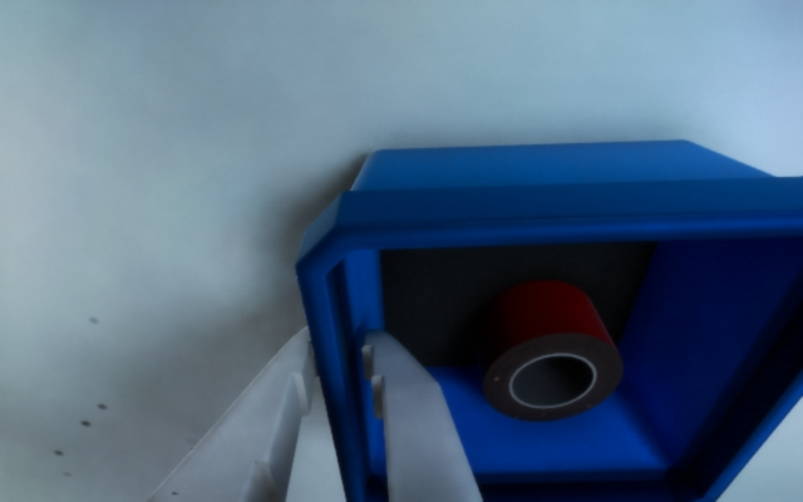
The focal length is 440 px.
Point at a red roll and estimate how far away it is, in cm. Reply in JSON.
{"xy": [537, 377], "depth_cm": 15.8}
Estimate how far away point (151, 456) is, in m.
0.23
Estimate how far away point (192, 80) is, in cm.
12.2
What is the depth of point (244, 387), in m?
0.20
